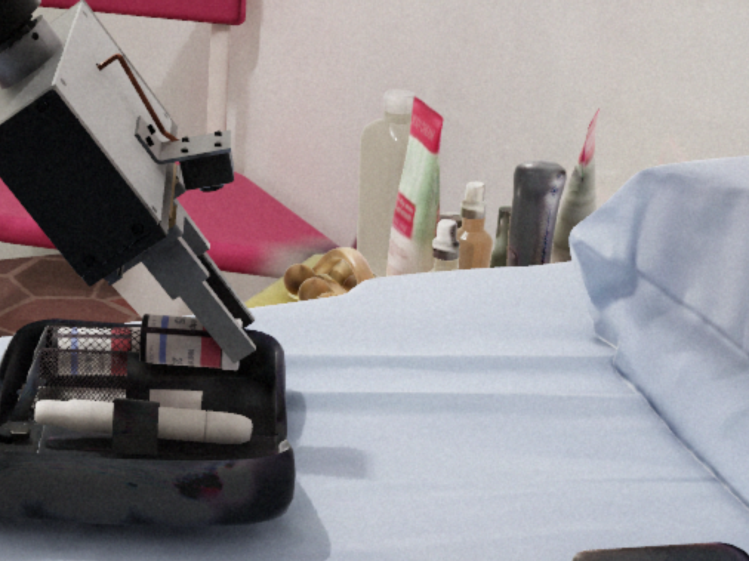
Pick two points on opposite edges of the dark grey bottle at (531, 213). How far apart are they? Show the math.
Physical span ≈ 3.9 cm
Edges: (510, 211), (557, 216)
Apparent span = sqrt((557 - 510)^2 + (216 - 211)^2) = 47 px
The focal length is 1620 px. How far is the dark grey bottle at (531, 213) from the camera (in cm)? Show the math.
Distance = focal length * physical span / apparent span = 1620 * 3.9 / 47 = 134.4 cm
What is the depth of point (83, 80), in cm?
73.4
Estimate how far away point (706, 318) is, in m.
0.867
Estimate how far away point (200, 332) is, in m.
0.809
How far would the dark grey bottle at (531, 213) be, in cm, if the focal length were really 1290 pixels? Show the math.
Distance = focal length * physical span / apparent span = 1290 * 3.9 / 47 = 107.0 cm
